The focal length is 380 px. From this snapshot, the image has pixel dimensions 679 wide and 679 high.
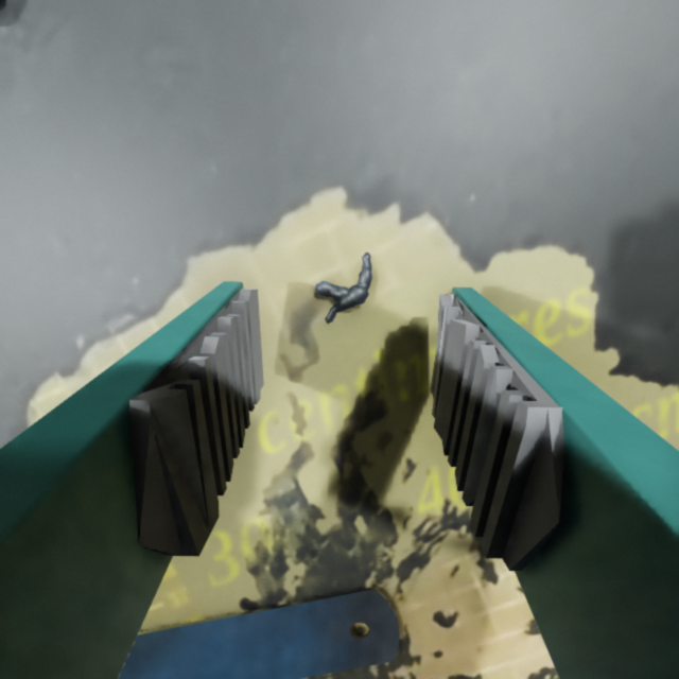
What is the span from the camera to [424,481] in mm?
104

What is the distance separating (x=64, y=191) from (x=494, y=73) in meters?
0.10

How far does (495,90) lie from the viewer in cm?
8.5

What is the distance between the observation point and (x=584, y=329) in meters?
0.10

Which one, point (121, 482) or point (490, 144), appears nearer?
point (121, 482)

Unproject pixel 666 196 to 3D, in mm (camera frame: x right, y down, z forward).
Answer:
(77, -34, 89)

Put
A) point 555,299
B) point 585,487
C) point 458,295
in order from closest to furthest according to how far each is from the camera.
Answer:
point 585,487 < point 458,295 < point 555,299

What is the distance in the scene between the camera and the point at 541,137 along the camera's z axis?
0.285 ft

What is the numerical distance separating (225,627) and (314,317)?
0.314 feet

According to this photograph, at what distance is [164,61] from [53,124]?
0.099 feet

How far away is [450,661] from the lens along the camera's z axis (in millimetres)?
115

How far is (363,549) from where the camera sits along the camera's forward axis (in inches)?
4.25

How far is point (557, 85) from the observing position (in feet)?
0.28

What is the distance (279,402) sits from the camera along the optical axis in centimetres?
10.0

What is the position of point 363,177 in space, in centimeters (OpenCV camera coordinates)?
(0.6, -3.8, 8.9)

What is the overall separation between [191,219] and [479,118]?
0.07 meters

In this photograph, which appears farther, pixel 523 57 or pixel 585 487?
pixel 523 57

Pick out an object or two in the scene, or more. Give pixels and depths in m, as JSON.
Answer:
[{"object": "dark grey branched fragment", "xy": [346, 300], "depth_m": 0.091}]
